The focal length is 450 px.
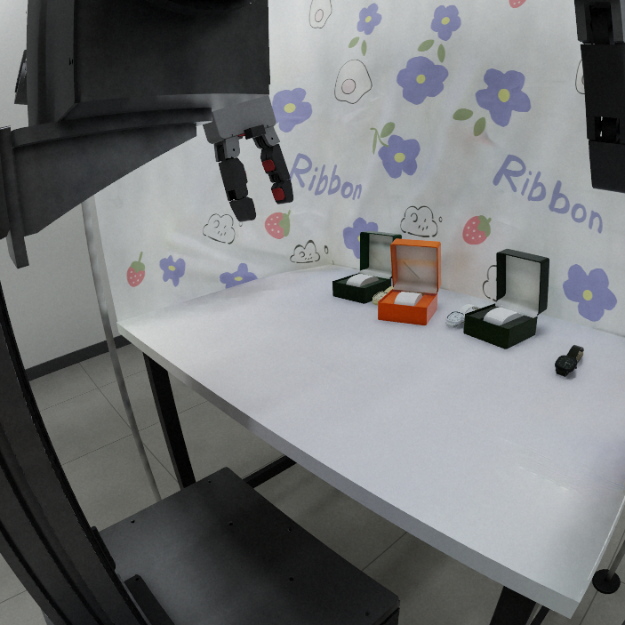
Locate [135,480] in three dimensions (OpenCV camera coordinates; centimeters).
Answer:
(-69.0, 62.6, 154.0)

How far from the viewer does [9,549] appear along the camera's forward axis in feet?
1.283

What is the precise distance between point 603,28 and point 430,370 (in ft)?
1.732

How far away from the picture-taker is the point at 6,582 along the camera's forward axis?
1019mm

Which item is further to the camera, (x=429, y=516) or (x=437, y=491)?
(x=437, y=491)

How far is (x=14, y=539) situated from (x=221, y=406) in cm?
35.1

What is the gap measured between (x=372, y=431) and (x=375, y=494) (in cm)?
11.4

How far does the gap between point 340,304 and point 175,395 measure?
145.8 centimetres

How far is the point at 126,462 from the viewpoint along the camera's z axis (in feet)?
5.402

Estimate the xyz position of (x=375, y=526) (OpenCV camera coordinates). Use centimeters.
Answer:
(18.9, 66.4, 126.7)

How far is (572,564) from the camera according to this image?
11.66 inches

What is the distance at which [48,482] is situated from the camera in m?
0.396

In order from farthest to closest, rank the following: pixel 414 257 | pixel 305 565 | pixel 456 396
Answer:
pixel 414 257
pixel 305 565
pixel 456 396

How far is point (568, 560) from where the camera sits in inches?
11.88

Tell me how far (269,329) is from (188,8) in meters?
0.658

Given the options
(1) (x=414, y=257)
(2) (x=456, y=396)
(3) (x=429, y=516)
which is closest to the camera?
(3) (x=429, y=516)

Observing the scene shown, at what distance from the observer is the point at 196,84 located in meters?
0.336

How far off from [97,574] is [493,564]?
0.461 m

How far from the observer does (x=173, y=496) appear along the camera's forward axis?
0.881 meters

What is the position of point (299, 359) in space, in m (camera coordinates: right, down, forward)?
(-0.022, 0.078, 0.738)

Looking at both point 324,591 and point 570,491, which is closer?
point 570,491

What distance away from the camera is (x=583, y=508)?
356mm

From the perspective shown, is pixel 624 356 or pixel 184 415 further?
pixel 184 415
